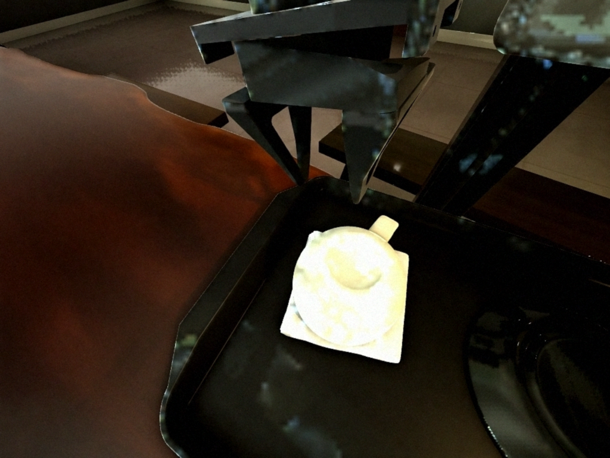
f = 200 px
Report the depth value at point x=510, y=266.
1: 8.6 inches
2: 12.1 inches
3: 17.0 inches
1: 8.6 inches

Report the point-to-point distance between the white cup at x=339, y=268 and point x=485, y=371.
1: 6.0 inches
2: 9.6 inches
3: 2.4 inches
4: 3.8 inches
1: 6.0 inches

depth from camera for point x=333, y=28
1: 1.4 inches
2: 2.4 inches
2: 2.4 inches

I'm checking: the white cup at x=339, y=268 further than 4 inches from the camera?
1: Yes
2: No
1: Yes

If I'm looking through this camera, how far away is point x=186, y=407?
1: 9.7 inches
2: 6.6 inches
2: 6.6 inches

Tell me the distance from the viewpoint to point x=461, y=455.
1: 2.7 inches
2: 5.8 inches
2: 5.8 inches

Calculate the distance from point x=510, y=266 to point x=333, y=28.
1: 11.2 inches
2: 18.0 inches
1: 11.2 inches

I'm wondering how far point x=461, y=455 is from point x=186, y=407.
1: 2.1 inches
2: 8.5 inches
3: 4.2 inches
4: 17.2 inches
2: 8.5 inches

